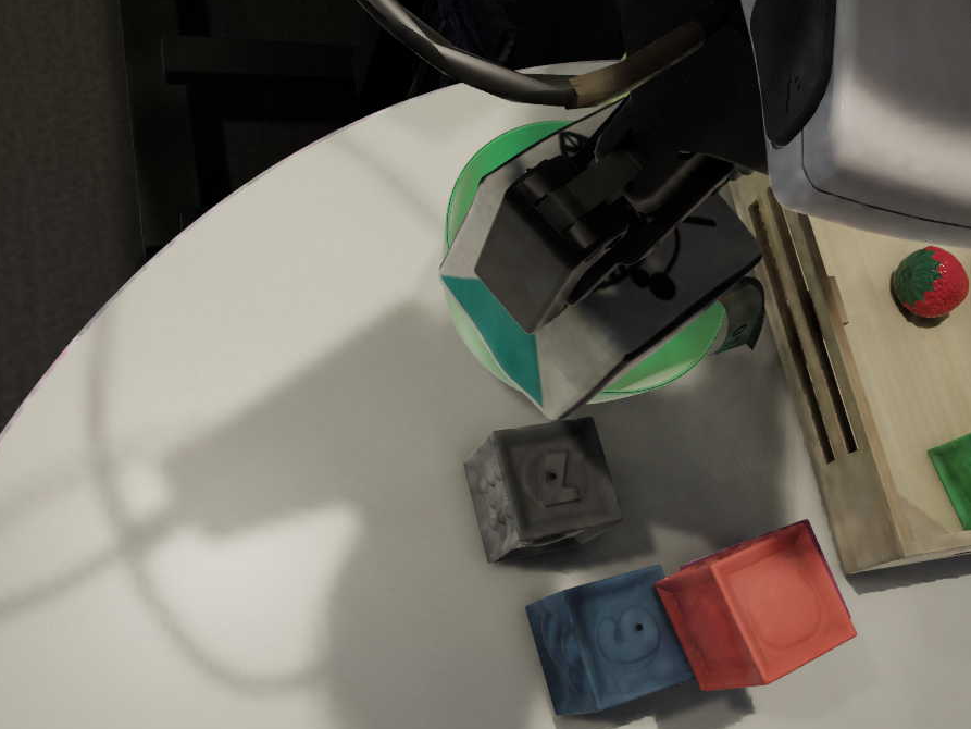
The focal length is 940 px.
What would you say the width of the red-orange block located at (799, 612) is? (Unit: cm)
roughly 7.4 cm
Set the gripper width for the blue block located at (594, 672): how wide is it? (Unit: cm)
Close to 7.0 cm.
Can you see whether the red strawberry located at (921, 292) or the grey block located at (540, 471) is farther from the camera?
The red strawberry is further away.
